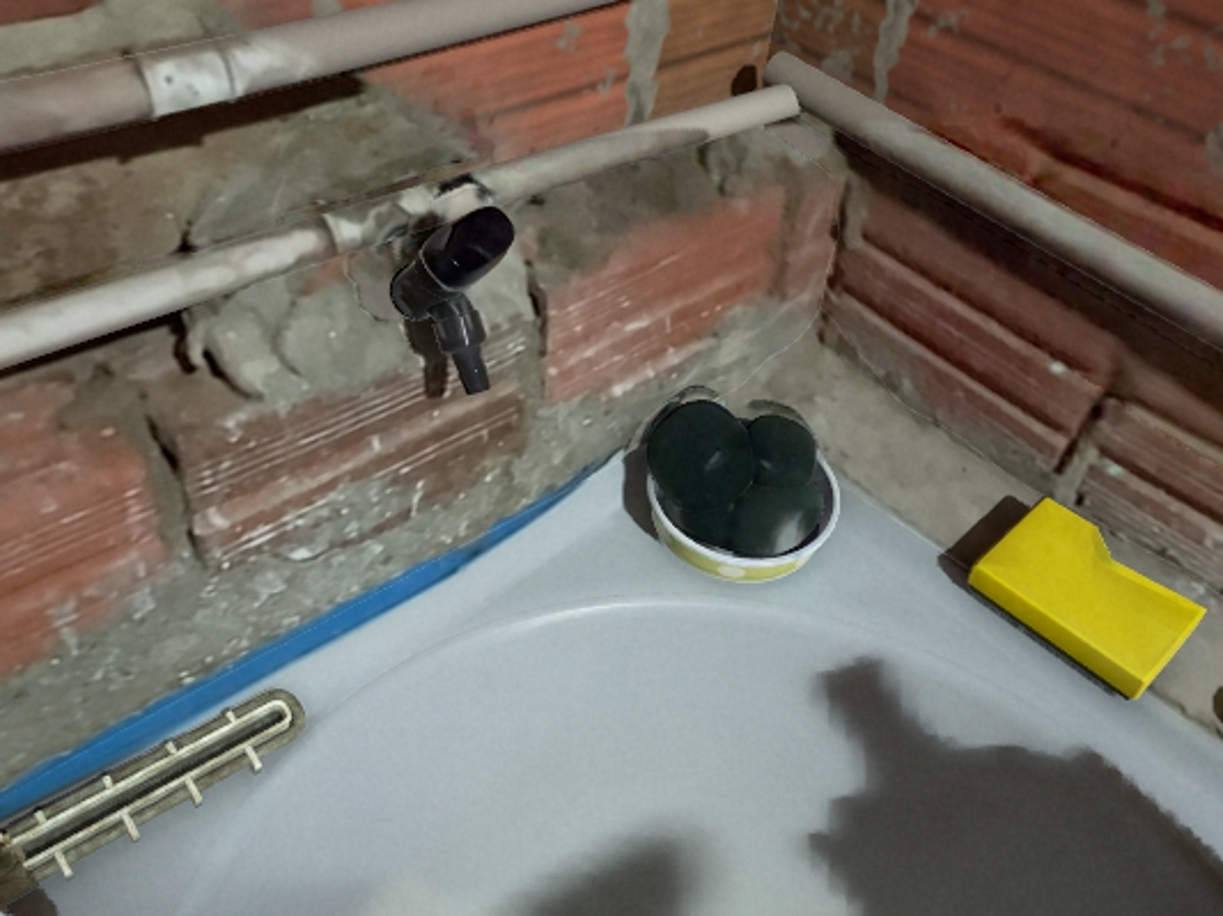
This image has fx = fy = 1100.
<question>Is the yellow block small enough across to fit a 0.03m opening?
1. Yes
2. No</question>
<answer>2</answer>
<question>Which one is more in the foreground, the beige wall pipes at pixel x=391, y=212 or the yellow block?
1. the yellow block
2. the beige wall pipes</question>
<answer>2</answer>
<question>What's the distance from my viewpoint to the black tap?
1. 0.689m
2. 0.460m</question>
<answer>2</answer>
